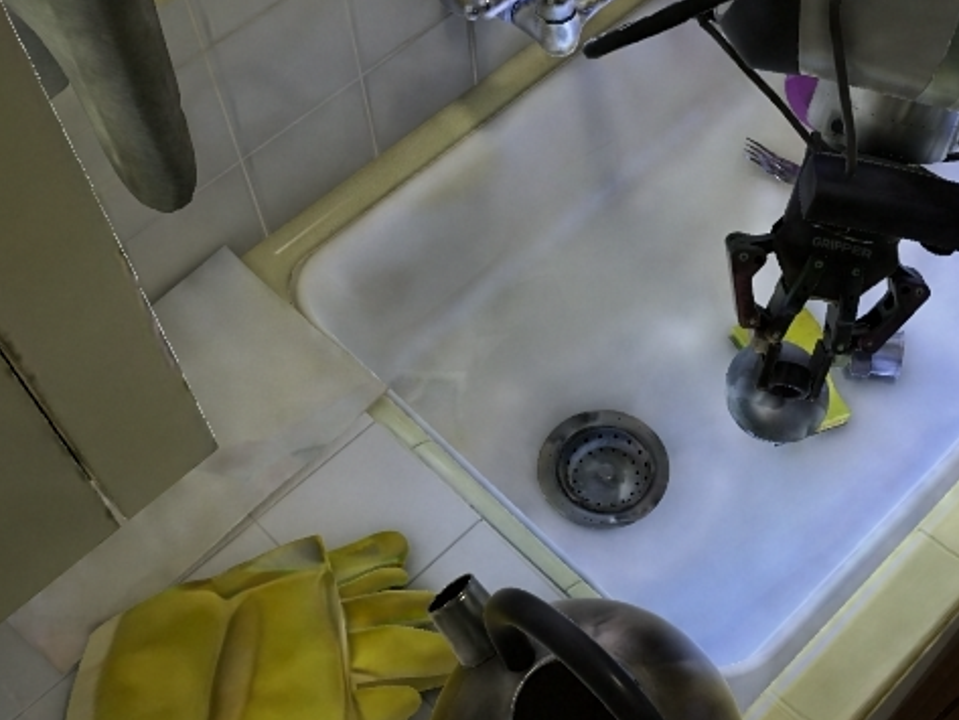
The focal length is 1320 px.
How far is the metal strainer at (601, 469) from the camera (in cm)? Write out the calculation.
True span ≈ 7.8 cm
Edges: (560, 469), (650, 469)
Apparent span = 650 − 560 = 90 px
Depth = focal length × true span / apparent span = 1320 × 7.8 / 90 = 114.4 cm
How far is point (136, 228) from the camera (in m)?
0.913
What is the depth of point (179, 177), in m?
0.424
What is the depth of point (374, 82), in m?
1.008
